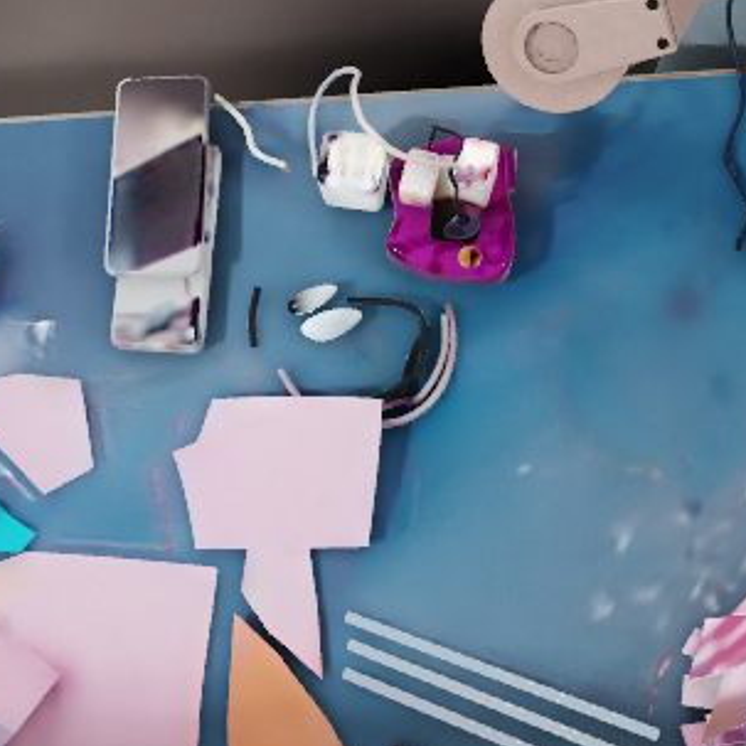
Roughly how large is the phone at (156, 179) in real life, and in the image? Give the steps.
True size ~ 15.9 cm
Edges: (152, 275), (162, 76)
Size in the image = sqrt((162 - 152)**2 + (275 - 76)**2) = 199 px
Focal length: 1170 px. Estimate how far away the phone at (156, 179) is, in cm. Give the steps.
Distance from the camera = focal length * true size / size in the image = 1170 * 15.9 / 199 = 93.5 cm
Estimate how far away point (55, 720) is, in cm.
80.3
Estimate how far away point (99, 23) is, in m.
1.82
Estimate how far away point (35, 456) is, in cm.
86.3
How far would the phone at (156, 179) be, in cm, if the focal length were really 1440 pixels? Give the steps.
Distance from the camera = focal length * true size / size in the image = 1440 * 15.9 / 199 = 115.1 cm
